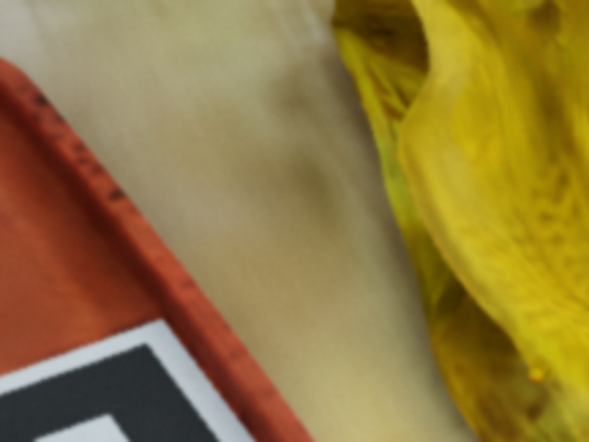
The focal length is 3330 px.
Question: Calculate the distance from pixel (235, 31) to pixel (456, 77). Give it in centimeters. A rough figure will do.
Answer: ~11 cm

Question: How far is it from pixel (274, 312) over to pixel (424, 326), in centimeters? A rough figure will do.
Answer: ~4 cm

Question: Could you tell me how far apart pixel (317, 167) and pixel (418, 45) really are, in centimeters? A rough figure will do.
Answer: ~5 cm

